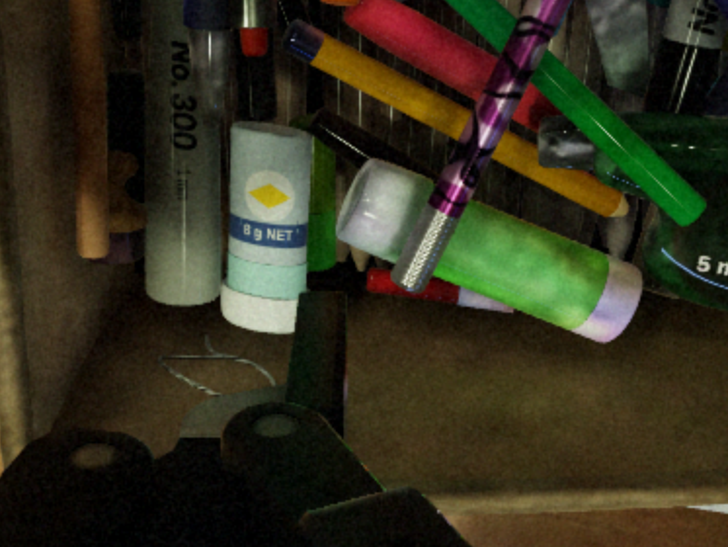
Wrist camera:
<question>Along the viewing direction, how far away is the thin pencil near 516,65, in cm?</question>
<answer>22.8</answer>
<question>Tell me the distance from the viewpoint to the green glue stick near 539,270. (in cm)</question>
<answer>26.0</answer>
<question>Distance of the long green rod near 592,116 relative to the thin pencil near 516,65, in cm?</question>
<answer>2.2</answer>
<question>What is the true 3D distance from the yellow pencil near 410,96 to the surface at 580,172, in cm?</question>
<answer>4.9</answer>
